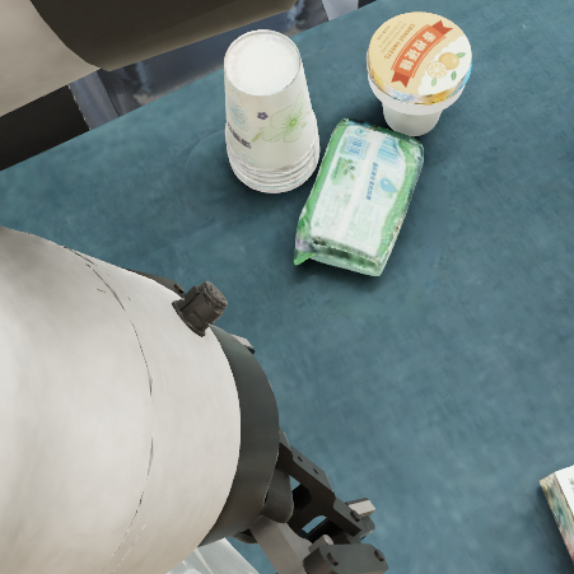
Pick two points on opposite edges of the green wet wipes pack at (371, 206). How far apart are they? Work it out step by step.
Real size ≈ 7.5 cm
Endpoints: (313, 186), (404, 218)
Size in the image = √((404 - 313)² + (218 - 186)²) = 96 px
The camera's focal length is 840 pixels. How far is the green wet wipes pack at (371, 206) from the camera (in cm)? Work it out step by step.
Depth = focal length × real size / size in the image = 840 × 7.5 / 96 = 65.6 cm
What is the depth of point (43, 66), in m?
0.134
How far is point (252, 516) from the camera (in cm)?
26.4
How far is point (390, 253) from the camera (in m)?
0.645
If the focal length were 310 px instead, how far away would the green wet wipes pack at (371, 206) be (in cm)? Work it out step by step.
Depth = focal length × real size / size in the image = 310 × 7.5 / 96 = 24.2 cm
